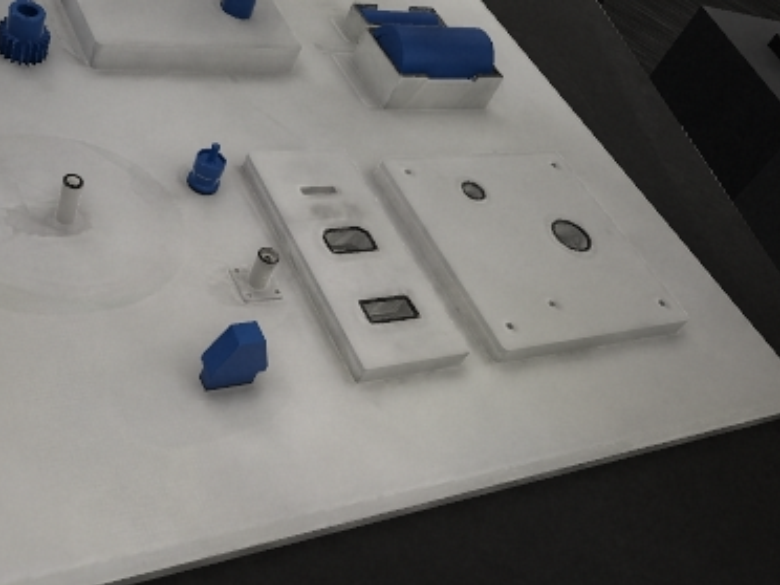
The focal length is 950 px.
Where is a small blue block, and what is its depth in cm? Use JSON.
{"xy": [235, 355], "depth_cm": 31.2}
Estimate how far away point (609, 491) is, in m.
0.362
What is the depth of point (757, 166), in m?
0.664
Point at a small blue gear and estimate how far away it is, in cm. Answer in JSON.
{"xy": [28, 42], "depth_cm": 40.4}
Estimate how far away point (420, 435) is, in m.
0.343
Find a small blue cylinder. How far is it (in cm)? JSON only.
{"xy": [206, 160], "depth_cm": 38.5}
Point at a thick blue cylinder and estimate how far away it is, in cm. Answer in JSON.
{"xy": [447, 45], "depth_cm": 47.4}
